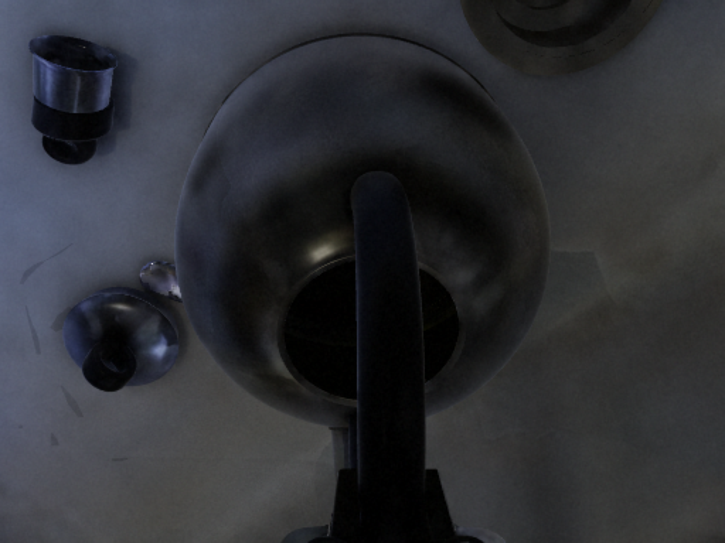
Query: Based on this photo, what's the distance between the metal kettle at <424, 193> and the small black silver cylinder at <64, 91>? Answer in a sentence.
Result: Between the metal kettle at <424, 193> and the small black silver cylinder at <64, 91>, the distance is 192 mm.
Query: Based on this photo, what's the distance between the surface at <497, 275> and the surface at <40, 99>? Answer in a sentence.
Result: Between the surface at <497, 275> and the surface at <40, 99>, the distance is 241 mm.
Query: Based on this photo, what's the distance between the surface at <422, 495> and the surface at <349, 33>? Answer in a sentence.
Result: Between the surface at <422, 495> and the surface at <349, 33>, the distance is 239 mm.
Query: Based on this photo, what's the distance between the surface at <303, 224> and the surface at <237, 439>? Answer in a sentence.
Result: Between the surface at <303, 224> and the surface at <237, 439>, the distance is 294 mm.
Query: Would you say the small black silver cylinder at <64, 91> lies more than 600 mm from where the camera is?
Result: No.
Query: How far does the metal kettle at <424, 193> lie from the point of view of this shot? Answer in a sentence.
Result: The range from the camera to the metal kettle at <424, 193> is 233 mm.
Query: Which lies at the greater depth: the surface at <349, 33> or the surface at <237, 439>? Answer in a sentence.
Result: Comparing the surface at <237, 439> and the surface at <349, 33>, the more distant object is the surface at <237, 439>.
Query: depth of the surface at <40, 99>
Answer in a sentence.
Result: Relative to the camera, the surface at <40, 99> sits at a depth of 308 mm.
